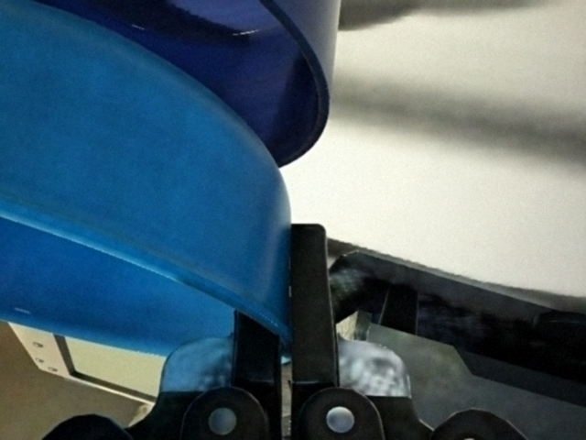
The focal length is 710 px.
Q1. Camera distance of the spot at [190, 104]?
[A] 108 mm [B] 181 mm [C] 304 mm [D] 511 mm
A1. [A]

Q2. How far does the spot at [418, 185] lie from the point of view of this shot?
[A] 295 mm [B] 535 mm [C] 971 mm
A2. [A]

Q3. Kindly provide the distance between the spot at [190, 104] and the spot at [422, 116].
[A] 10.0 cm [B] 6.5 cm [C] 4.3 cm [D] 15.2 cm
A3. [D]

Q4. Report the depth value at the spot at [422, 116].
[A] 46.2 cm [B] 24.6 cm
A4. [B]

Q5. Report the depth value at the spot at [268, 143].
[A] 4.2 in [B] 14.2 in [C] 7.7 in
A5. [C]

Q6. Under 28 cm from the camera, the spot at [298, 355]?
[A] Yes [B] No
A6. [A]

